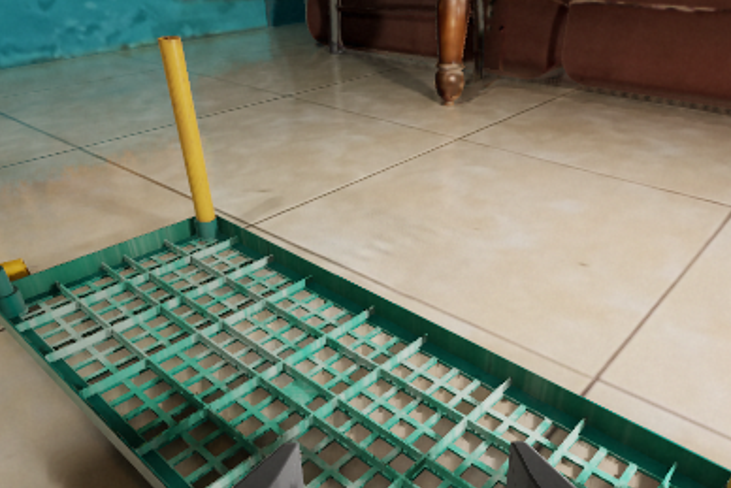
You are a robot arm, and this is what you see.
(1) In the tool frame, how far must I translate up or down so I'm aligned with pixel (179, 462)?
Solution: Move 17.3cm down.
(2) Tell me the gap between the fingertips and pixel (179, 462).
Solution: Around 29.5cm to pixel (179, 462).
